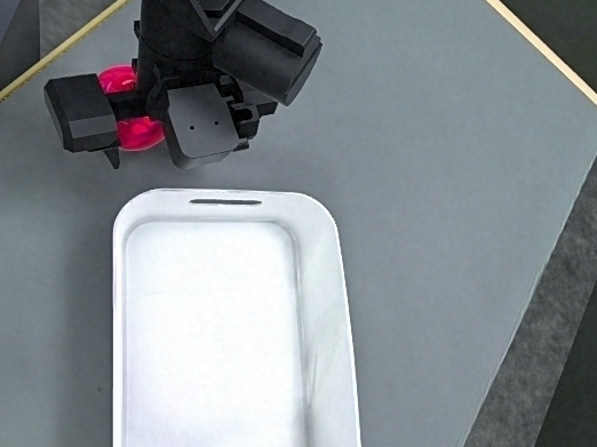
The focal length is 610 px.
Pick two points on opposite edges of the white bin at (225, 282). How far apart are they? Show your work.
True size ≈ 21.6 cm
Edge pixels: (113, 362), (354, 362)
Size in the image = 354 - 113 = 241 px
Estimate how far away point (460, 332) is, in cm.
74.3
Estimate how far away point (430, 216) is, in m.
0.771
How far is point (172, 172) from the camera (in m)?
0.639
